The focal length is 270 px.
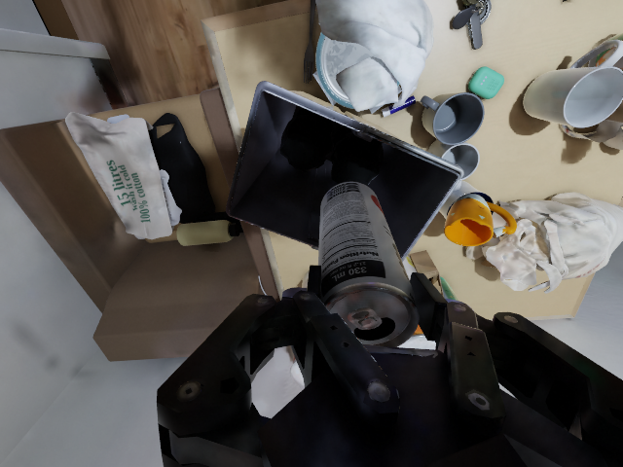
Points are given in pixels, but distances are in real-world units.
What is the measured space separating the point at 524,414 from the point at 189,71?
1.531m

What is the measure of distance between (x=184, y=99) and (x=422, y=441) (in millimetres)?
1026

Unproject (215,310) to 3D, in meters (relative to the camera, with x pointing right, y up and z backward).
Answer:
(-0.311, -0.251, -0.875)

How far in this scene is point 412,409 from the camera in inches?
2.84

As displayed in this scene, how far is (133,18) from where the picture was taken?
3.756 feet

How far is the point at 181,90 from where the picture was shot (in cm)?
127.3

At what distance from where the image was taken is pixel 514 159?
0.605 metres

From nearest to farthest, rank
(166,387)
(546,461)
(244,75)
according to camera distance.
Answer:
(546,461) < (166,387) < (244,75)

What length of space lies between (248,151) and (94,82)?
1332 mm

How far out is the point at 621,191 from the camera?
628 millimetres

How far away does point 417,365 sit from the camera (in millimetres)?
88

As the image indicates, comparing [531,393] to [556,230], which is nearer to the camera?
[531,393]

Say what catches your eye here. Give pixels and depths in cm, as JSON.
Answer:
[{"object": "white cloth", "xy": [394, 19], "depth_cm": 40.8}, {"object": "keys", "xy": [470, 14], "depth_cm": 47.3}, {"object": "white bag", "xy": [132, 167], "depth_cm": 86.6}, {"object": "orange mug", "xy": [469, 227], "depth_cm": 58.9}, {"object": "grey cup", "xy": [445, 120], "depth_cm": 56.7}, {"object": "cream cloth bag", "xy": [551, 246], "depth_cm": 57.7}]

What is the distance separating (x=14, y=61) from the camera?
33.64 inches

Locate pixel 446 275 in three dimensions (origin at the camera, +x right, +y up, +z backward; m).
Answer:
(0.388, -0.122, -0.775)

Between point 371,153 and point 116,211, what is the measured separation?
1.041 m

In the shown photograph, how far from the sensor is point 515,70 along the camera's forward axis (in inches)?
20.57

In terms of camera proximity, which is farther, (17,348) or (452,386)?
(17,348)
